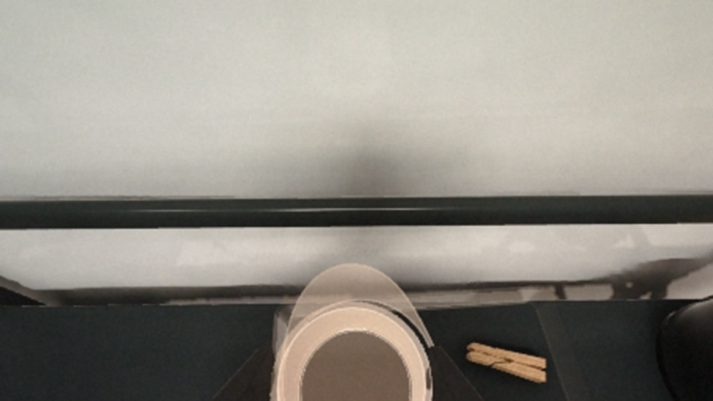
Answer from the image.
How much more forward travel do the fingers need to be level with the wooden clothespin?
0.042 m

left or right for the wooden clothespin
Right

